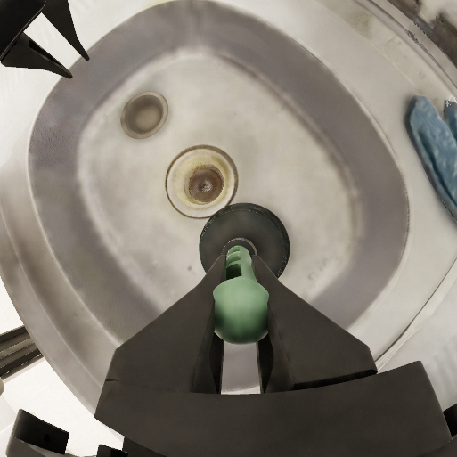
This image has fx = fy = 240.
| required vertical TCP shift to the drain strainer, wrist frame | 61 millimetres up |
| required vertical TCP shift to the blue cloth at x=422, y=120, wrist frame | 75 millimetres up |
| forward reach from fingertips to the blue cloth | 84 millimetres |
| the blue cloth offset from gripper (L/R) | 162 millimetres to the right |
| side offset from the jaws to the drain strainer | 130 millimetres to the left |
